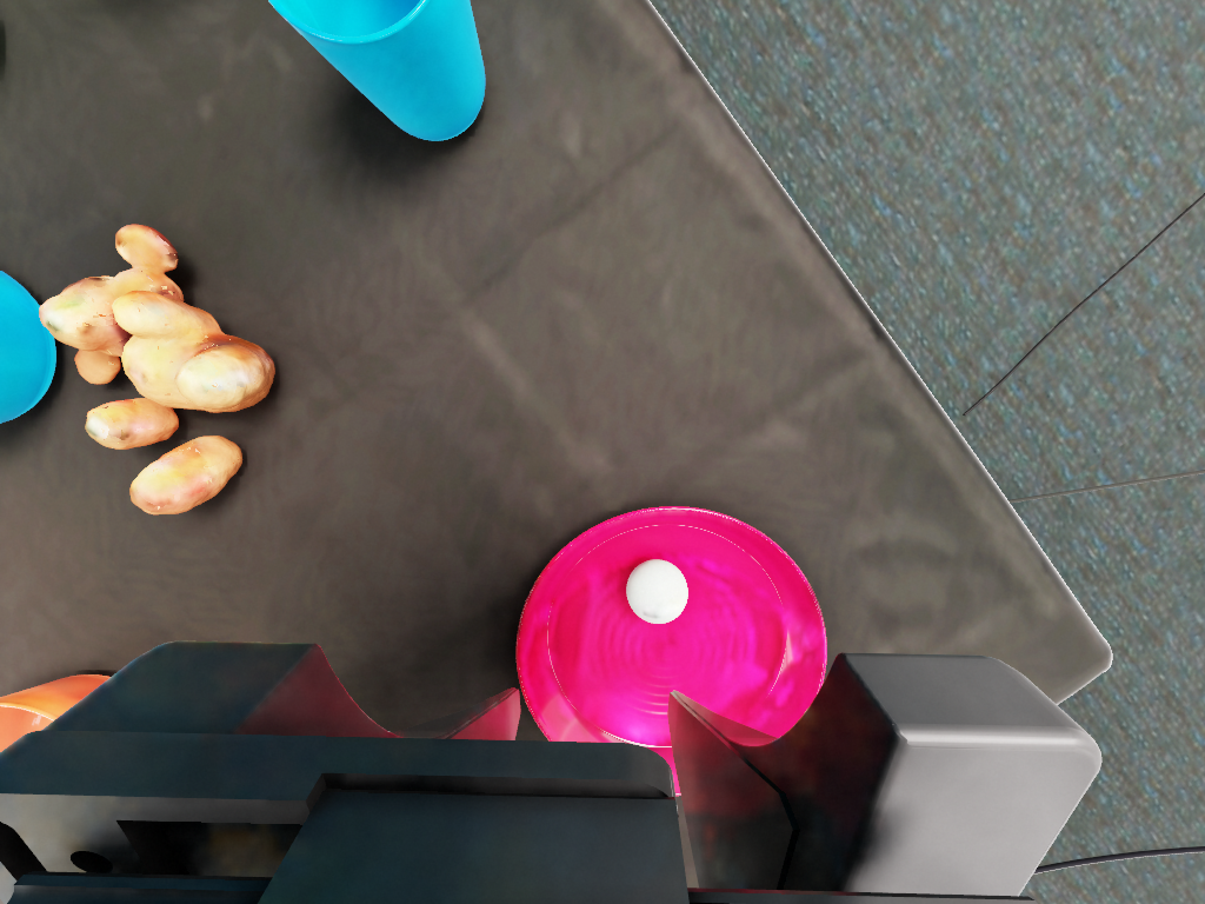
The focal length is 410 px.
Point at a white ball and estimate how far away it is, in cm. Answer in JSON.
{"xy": [653, 597], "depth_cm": 22.8}
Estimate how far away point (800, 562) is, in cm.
26.4
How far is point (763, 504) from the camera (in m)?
0.260
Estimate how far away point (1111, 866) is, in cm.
92.1
